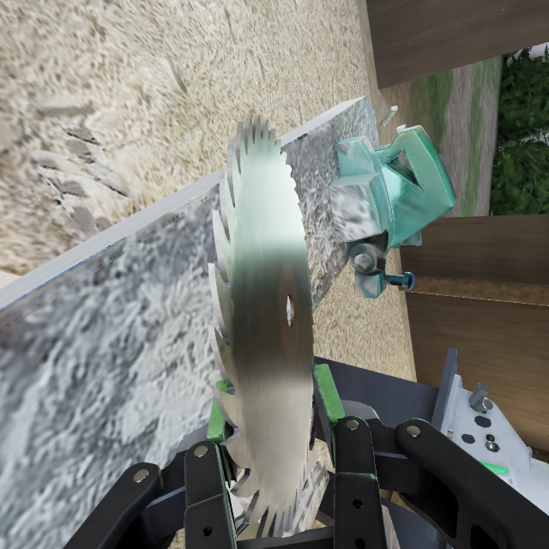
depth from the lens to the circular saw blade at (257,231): 170 mm
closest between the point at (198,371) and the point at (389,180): The point at (198,371)
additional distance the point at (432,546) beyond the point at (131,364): 620 mm
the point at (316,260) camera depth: 391 mm
